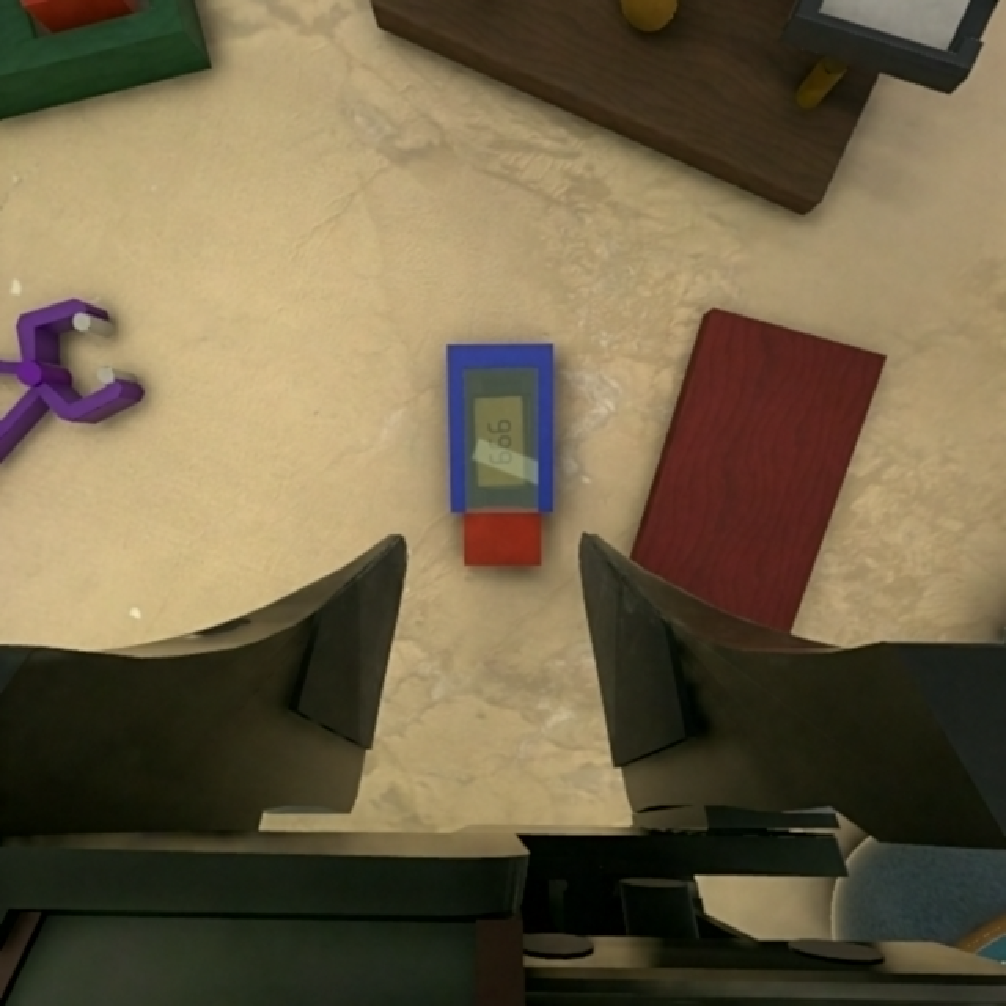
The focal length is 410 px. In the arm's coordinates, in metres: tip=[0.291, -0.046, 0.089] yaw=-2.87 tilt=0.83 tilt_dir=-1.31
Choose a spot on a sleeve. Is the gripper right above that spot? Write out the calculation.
Sleeve: pixel (502, 447)
Where the gripper would land: (499, 511)
Error right in the image ≈ 0.002 m
Error up in the image ≈ 0.029 m
Image right, in the arm's axes = (cos(yaw), sin(yaw)) = (cos(-2.87), sin(-2.87)) = (-0.963, -0.268)
Image up, in the arm's axes = (-sin(yaw), cos(yaw)) = (0.268, -0.963)
Move = error right × image right + error up × image up = 0.002 × (-0.963, -0.268) + 0.029 × (0.268, -0.963) = (0.006, -0.028) m
Goal = tip + move = (0.291, -0.046) + (0.006, -0.028) = (0.297, -0.074) m
Distance to move = √(0.006² + (-0.028)²) = 0.029 m
Lined up (within 0.02 m)? 0.029 ≥ 0.02, so no
